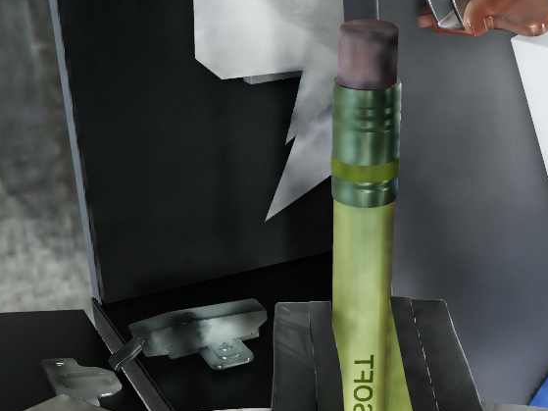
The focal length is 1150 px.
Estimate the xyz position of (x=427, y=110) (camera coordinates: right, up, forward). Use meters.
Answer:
(0.039, 0.024, 0.291)

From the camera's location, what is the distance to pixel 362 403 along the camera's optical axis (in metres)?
0.146

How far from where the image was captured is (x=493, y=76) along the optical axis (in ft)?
0.970

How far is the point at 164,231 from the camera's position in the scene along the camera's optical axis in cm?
66.0

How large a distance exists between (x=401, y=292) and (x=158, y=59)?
1.171ft

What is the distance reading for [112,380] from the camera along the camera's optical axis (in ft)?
1.927

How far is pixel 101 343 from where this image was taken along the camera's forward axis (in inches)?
25.03

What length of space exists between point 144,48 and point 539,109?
1.190 feet

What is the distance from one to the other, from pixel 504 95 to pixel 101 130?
1.199 ft

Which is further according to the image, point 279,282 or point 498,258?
point 279,282

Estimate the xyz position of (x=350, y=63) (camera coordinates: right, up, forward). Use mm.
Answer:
(9, 16, 129)

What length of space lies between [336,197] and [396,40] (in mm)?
20

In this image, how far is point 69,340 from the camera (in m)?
0.635

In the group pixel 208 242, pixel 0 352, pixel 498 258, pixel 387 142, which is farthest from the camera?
pixel 208 242

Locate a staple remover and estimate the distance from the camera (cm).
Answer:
(482,5), 25.8 cm

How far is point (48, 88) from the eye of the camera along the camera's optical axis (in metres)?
0.742

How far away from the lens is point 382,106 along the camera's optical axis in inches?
5.10

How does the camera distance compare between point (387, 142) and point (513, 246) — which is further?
point (513, 246)
